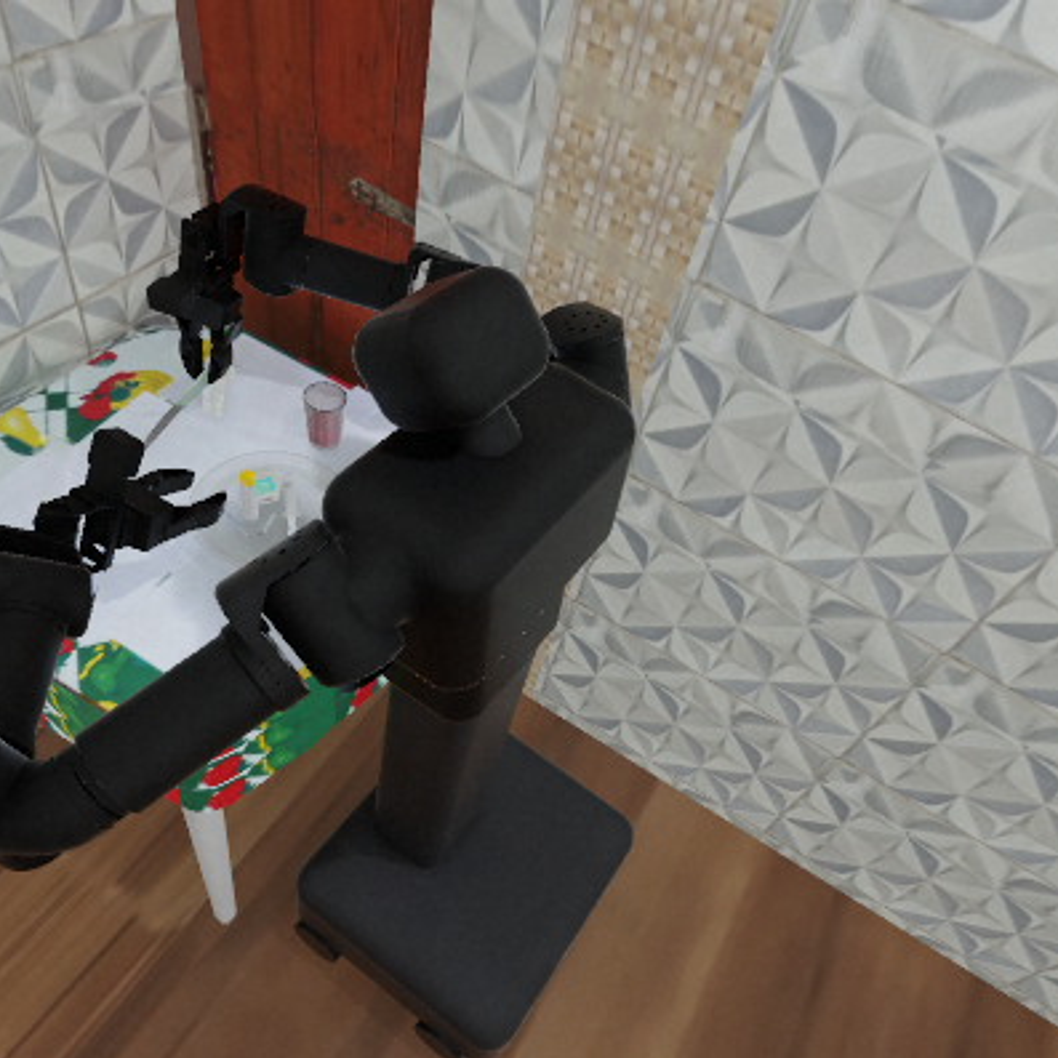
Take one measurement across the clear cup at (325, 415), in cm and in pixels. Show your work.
True size: about 11.1 cm
Edges: (325, 381), (325, 450)
Apparent size = 450 - 381 = 69 px
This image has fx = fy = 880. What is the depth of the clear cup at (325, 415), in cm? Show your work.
Depth = focal length * true size / apparent size = 880 * 11.1 / 69 = 141.6 cm
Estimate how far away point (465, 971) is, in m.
1.45
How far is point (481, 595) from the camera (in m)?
0.80
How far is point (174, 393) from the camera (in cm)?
147.0
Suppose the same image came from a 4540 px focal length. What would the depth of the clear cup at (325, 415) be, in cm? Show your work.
Depth = focal length * true size / apparent size = 4540 * 11.1 / 69 = 730.3 cm
